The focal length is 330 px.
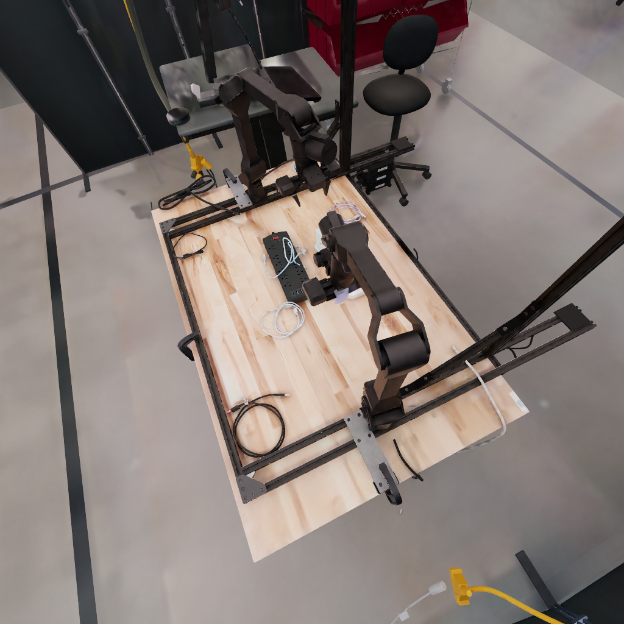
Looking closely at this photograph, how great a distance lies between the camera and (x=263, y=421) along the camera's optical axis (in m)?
0.874

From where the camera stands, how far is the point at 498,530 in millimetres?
1416

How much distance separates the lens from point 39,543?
1495mm

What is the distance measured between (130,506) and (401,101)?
2.564 metres

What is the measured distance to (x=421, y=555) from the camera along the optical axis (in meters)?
1.390

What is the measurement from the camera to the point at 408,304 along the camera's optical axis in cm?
101.7

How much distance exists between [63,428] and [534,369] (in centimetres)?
252.7

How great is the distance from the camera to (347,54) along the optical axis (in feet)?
3.131

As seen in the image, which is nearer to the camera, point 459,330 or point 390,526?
point 459,330

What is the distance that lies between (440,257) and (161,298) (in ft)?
6.001

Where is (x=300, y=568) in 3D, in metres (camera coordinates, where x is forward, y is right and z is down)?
(1.393, -0.048, 1.093)

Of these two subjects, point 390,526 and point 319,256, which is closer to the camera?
point 319,256

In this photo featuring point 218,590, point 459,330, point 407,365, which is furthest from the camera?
point 218,590

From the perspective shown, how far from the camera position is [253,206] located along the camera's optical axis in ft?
4.120

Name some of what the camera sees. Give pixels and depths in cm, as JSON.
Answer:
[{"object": "black coiled cable", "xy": [280, 417], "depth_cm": 86.6}]

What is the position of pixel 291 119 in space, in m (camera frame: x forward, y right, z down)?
(0.788, -0.049, -0.463)

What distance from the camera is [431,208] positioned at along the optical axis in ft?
7.674

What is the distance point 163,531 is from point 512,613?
1.492 meters
